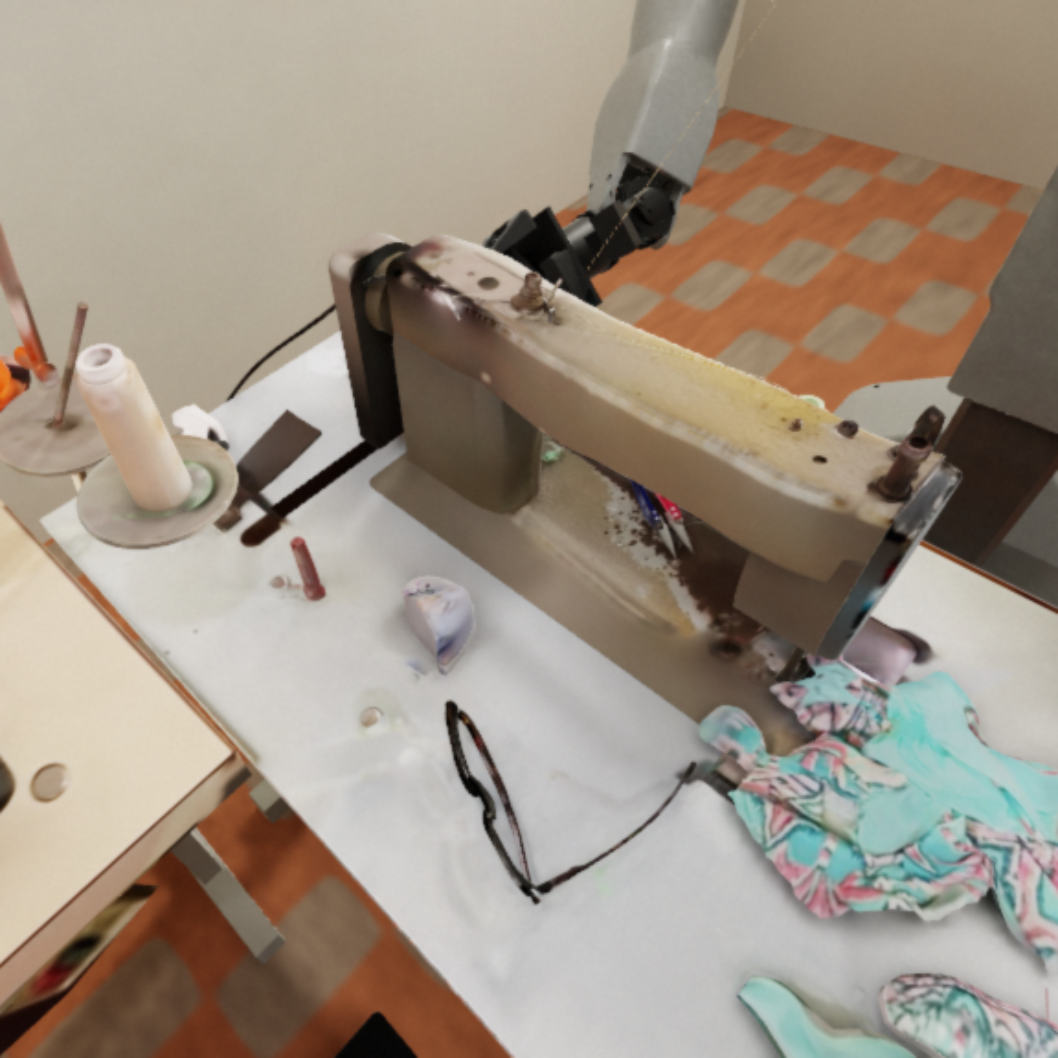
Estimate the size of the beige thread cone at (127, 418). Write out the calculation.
Actual size ≈ 11.6 cm
Opposite edges: (91, 347), (172, 508)
Size in pixels = sqrt((172 - 91)^2 + (508 - 347)^2) = 180 px
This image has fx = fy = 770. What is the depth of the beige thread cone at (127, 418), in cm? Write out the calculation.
Depth = focal length * actual size / size in pixels = 770 * 11.6 / 180 = 49.6 cm
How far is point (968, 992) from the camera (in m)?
0.450
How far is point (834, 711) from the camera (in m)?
0.556
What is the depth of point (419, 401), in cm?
70.5
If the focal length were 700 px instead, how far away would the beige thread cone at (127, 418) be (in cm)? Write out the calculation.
Depth = focal length * actual size / size in pixels = 700 * 11.6 / 180 = 45.1 cm
